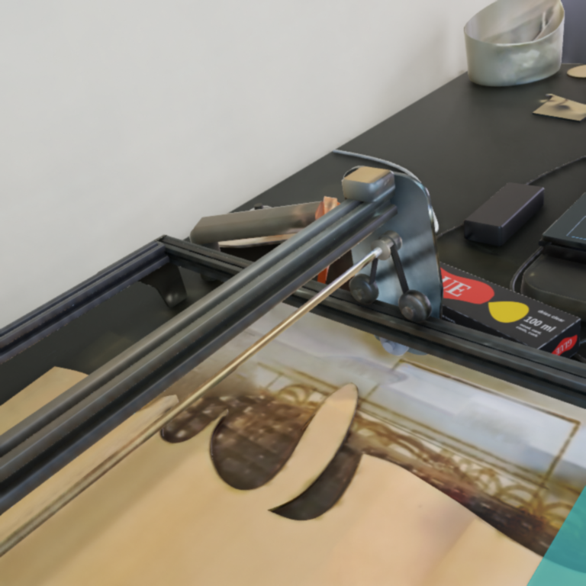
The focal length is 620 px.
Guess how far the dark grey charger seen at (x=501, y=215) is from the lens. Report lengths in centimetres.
67.2 cm
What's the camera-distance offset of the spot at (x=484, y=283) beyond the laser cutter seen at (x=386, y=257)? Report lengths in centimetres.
12.1 cm
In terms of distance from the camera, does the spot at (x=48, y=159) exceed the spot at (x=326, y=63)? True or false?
False
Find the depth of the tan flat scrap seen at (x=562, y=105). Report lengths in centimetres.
97.5 cm
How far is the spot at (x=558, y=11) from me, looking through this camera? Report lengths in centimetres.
111.9 cm
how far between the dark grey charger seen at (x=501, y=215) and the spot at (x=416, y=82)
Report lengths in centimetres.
58.5 cm
